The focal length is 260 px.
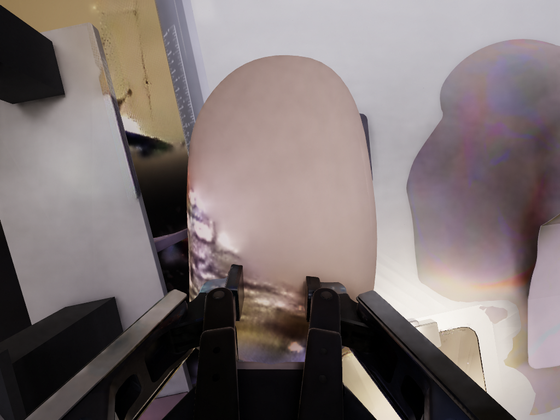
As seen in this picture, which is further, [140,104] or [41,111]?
[140,104]

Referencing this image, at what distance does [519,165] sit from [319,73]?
28.3 centimetres

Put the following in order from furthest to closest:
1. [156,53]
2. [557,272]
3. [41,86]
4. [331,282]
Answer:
[156,53]
[41,86]
[557,272]
[331,282]

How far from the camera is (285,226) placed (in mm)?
125

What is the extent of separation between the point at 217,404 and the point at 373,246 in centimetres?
9.9

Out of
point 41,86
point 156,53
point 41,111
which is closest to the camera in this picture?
point 41,86

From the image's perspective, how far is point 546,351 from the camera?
0.938 feet

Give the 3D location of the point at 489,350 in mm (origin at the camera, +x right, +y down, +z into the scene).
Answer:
(249, 167, 306)

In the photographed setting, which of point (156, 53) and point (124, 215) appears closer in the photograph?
point (124, 215)

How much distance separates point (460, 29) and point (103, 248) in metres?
0.720

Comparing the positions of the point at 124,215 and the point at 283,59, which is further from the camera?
the point at 124,215

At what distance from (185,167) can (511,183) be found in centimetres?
96.6

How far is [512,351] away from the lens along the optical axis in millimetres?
307

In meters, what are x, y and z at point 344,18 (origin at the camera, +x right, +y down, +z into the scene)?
(0.070, -0.207, 0.279)

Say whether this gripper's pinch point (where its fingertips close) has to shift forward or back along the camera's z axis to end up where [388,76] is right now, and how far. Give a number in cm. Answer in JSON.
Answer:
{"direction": "forward", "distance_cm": 12.4}

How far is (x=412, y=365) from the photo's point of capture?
0.286 ft

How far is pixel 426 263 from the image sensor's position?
0.963 ft

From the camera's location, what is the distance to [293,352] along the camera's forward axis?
0.165 meters

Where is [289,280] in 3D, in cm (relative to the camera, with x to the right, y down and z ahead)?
(0.5, 3.6, 13.3)

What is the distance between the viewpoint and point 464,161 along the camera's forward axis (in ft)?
0.911

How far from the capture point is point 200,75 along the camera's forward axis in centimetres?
27.5

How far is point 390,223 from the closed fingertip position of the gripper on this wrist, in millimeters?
186

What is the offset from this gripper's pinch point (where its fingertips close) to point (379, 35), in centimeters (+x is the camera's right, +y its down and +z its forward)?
(11.2, -22.1, 12.2)

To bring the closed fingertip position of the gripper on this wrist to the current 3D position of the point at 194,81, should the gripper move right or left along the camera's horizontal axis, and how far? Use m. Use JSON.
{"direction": "left", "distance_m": 0.088}

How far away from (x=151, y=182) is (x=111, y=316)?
58.0cm

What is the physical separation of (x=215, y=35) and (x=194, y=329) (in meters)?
0.292

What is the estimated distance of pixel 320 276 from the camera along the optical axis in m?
0.128
